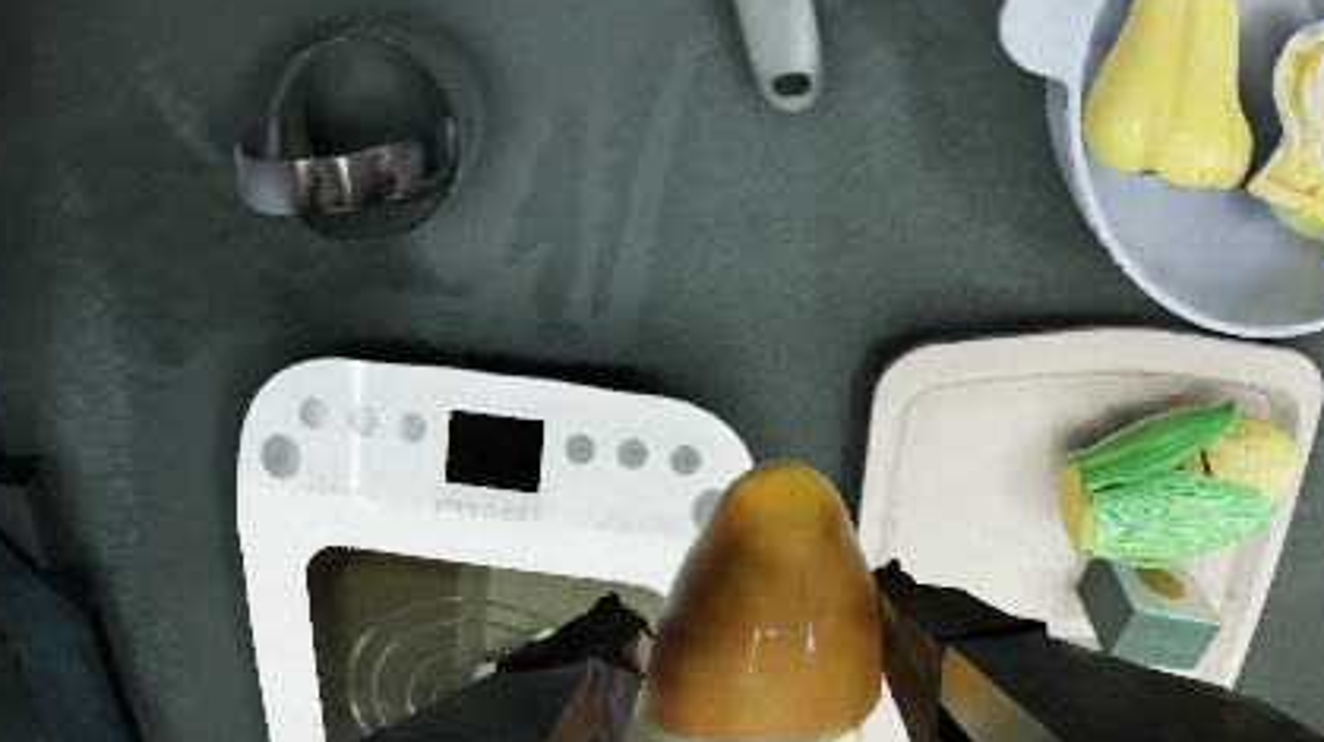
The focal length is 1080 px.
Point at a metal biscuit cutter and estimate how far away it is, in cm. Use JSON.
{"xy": [336, 206], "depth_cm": 21.8}
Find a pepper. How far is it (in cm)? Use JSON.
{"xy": [1192, 58], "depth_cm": 24.8}
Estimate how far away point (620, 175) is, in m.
0.29
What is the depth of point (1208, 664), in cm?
36.0
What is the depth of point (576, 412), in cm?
29.3
